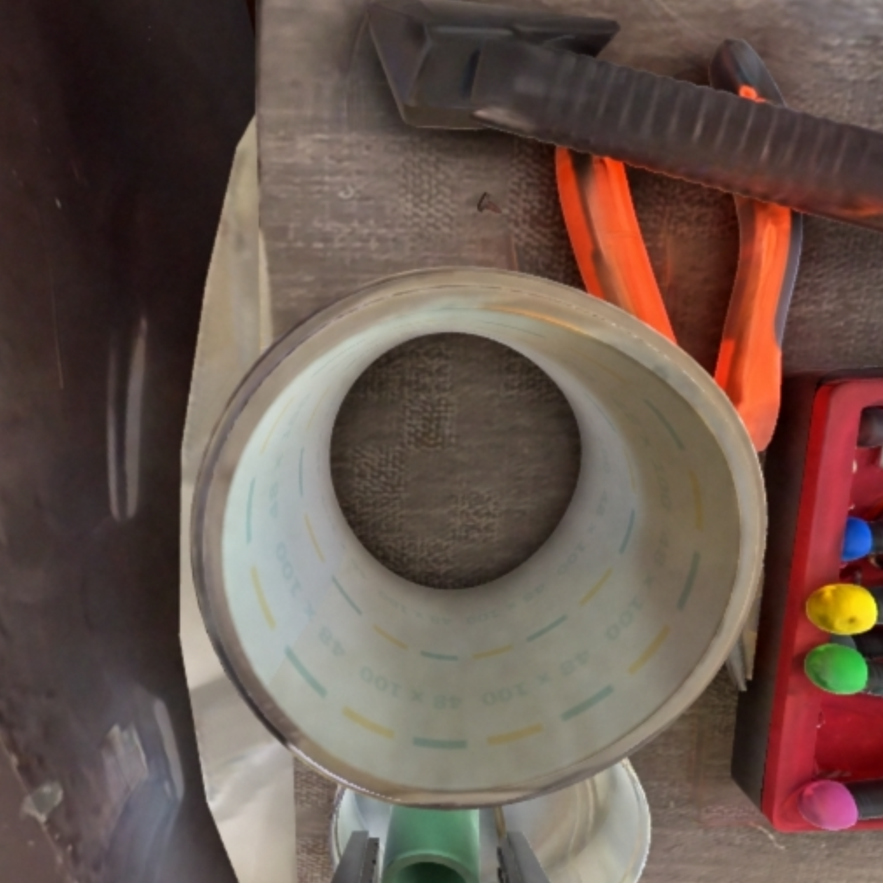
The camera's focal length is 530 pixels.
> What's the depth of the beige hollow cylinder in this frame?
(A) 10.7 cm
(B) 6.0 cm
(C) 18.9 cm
A
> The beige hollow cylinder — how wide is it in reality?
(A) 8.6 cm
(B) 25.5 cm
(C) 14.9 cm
A
